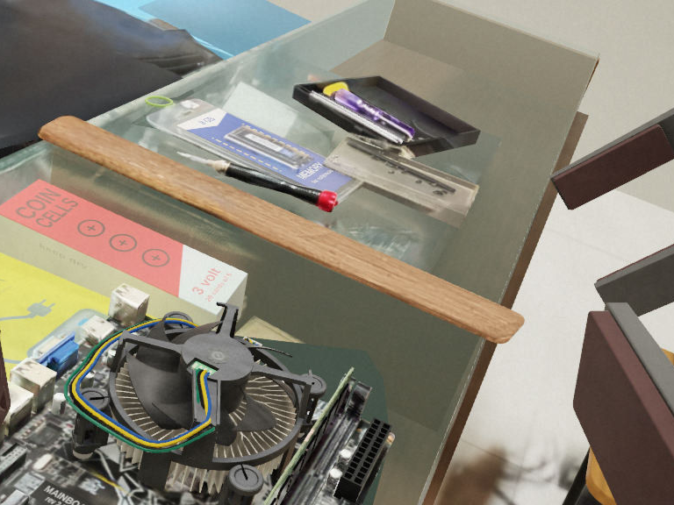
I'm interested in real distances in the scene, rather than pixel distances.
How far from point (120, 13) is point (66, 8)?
0.068m

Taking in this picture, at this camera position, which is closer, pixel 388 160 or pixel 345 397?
pixel 345 397

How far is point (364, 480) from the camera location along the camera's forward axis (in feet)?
1.306

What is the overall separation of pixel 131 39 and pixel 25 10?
144 millimetres

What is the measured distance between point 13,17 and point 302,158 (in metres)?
0.435

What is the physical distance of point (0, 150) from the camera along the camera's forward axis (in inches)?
25.54

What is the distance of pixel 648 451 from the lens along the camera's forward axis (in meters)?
0.115

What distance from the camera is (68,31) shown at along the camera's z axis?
0.920m

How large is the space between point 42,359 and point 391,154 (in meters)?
0.432

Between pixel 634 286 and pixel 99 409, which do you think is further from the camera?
pixel 99 409

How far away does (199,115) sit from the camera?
74.4 cm

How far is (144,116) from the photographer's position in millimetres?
710

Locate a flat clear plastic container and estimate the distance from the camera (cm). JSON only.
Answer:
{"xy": [376, 177], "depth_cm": 71.7}

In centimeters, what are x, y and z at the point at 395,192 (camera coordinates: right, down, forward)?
(4.8, -4.9, 70.7)

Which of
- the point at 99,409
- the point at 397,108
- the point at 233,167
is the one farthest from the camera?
the point at 397,108

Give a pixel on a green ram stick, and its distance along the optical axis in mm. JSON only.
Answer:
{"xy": [333, 407], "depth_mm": 416}

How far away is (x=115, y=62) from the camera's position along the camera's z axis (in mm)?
839

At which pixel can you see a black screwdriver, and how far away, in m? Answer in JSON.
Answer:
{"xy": [295, 190], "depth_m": 0.654}

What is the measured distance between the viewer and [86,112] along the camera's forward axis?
0.725 metres

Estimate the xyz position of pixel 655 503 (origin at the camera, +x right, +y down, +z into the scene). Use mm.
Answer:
(41, 32, 113)
